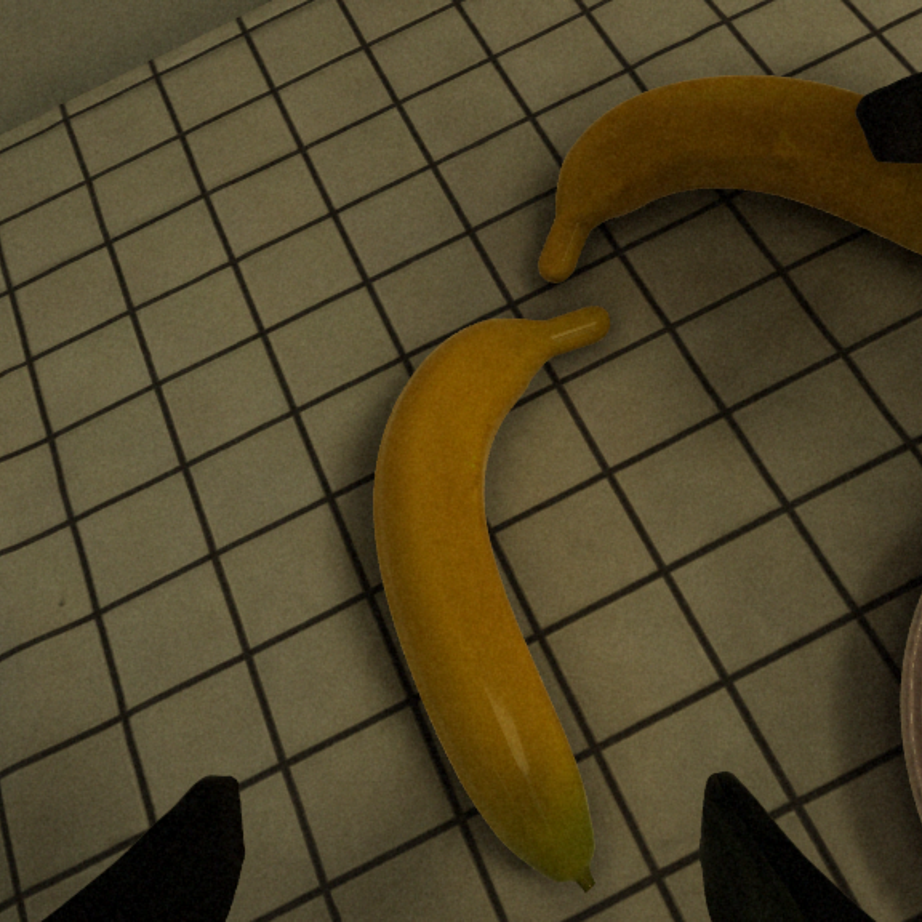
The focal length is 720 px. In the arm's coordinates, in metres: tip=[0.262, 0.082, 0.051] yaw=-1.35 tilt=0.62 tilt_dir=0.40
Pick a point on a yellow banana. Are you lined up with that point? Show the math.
Yellow banana: pixel (706, 117)
Going straight down, the gripper lands at: (503, 779)
Error right in the picture ≈ 0.074 m
Error up in the picture ≈ 0.217 m
Picture right, in the arm's axes = (cos(yaw), sin(yaw)) = (cos(-1.35), sin(-1.35)) = (0.219, -0.976)
Picture up, in the arm's axes = (-sin(yaw), cos(yaw)) = (0.976, 0.219)
Move = error right · picture right + error up · picture up = 0.074 · (0.219, -0.976) + 0.217 · (0.976, 0.219) = (0.228, -0.025) m
Target = tip + move = (0.262, 0.082) + (0.228, -0.025) = (0.490, 0.057) m
Distance to move = √(0.228² + (-0.025)²) = 0.229 m
Lined up (within 0.02 m)? 0.229 ≥ 0.02, so no
